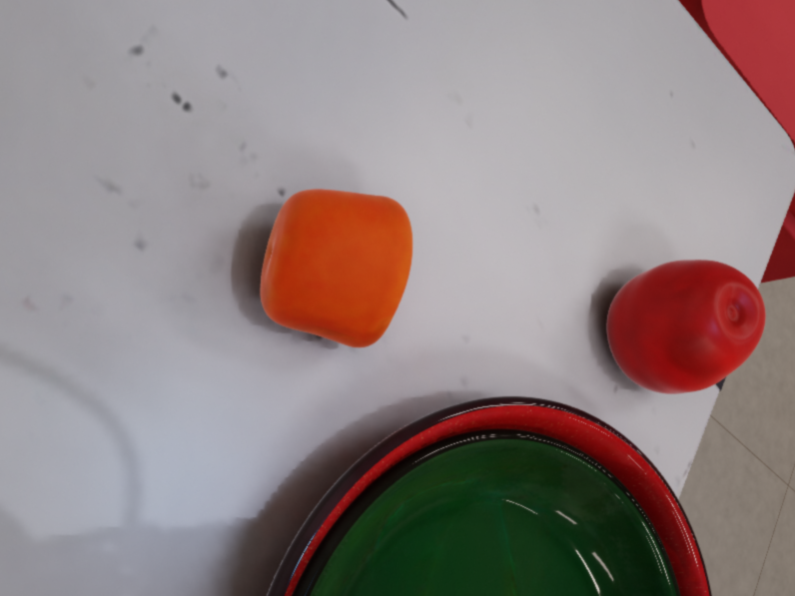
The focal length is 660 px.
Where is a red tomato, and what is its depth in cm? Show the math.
Pixel: (681, 337)
Opposite edges: (657, 265), (716, 383)
Size in pixels = √((716 − 657)² + (383 − 265)²) = 132 px
Actual size ≈ 6.8 cm
Distance = focal length × actual size ÷ size in pixels = 660 × 6.8 ÷ 132 = 34.0 cm
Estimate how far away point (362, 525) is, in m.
0.26
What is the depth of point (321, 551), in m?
0.24
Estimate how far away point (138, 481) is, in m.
0.26
